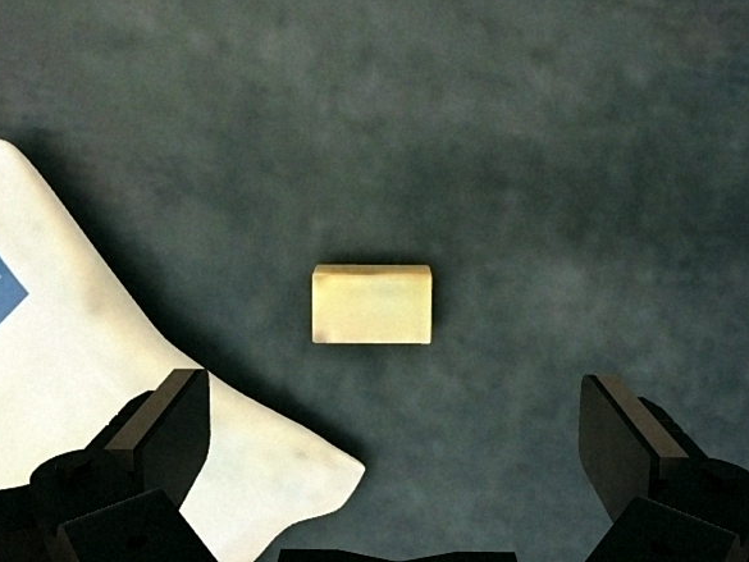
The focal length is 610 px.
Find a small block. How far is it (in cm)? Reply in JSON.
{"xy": [388, 311], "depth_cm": 20.9}
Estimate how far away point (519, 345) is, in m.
0.228
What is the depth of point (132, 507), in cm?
7.8
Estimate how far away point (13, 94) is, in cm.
21.6
